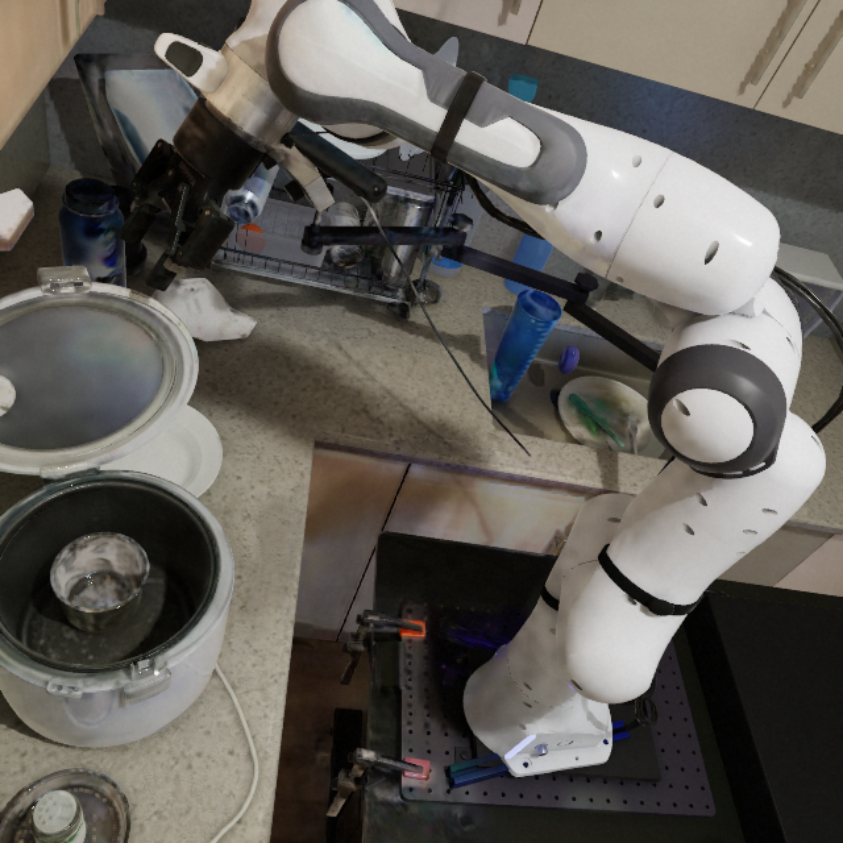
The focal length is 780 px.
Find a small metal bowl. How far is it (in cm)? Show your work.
Pixel: (98, 573)
Endpoints: (99, 532), (99, 631)
Apparent size = 631 − 532 = 99 px
True size ≈ 11.6 cm
Distance = focal length × true size ÷ apparent size = 780 × 11.6 ÷ 99 = 91.4 cm
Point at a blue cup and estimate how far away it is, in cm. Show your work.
Pixel: (538, 316)
Endpoints: (502, 335), (535, 356)
Apparent size = √((535 − 502)² + (356 − 335)²) = 39 px
True size ≈ 8.2 cm
Distance = focal length × true size ÷ apparent size = 780 × 8.2 ÷ 39 = 164.0 cm
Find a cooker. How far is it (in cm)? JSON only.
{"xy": [59, 391], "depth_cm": 83.2}
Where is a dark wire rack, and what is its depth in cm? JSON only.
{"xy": [328, 274], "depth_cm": 156.5}
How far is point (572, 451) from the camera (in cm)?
147.3
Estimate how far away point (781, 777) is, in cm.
109.0
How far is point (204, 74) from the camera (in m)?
0.68
